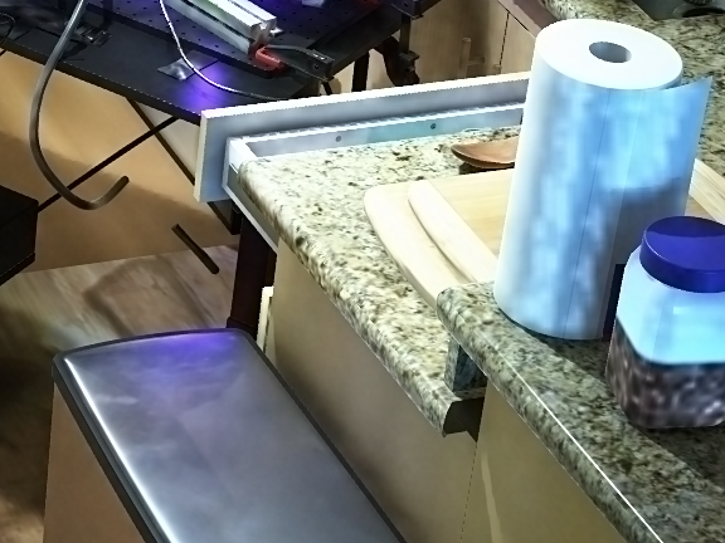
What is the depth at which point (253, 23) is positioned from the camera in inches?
151.42

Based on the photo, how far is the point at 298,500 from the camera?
10.555ft

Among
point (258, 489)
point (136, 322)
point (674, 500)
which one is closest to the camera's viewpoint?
point (674, 500)

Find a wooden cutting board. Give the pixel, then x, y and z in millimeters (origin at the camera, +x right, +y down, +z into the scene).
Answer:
(400, 249), at (41, -24, 3256)

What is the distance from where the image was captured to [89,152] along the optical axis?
5.120 meters

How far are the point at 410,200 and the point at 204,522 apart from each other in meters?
0.437

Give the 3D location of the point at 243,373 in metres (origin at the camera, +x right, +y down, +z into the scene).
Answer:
(-0.134, 0.116, 3.416)

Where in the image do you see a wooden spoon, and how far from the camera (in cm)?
(507,152), 348.1 cm

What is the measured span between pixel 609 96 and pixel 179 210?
2.250 m

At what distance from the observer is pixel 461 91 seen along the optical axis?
12.231 ft

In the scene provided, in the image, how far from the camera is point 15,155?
16.676ft

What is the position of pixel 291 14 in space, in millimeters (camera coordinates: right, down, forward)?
(-94, -338, 3978)

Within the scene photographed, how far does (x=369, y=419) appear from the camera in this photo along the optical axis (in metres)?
3.286

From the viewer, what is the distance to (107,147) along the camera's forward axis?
5141 millimetres

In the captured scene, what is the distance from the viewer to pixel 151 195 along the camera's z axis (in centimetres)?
502.1

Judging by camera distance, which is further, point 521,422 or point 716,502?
point 521,422

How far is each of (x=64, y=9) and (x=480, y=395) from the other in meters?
1.115

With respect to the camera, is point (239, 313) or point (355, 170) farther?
point (239, 313)

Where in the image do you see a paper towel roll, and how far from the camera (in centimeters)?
(578,210), 287.1 centimeters

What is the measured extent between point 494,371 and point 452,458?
0.223 meters
